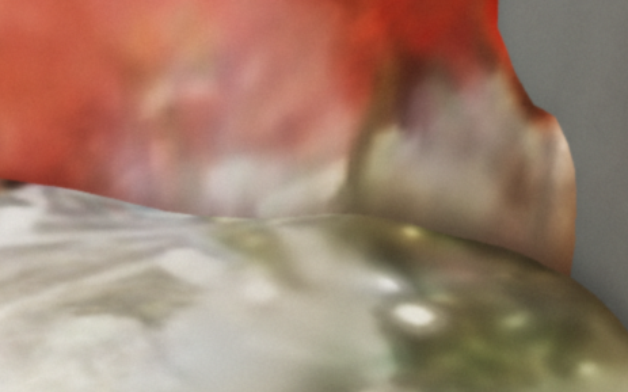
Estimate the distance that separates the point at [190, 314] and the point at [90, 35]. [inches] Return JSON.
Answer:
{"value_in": 1.7}
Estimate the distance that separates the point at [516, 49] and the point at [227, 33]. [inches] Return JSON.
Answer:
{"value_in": 1.6}
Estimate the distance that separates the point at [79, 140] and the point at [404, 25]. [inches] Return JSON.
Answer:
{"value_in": 1.9}
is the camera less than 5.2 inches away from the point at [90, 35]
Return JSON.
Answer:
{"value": false}
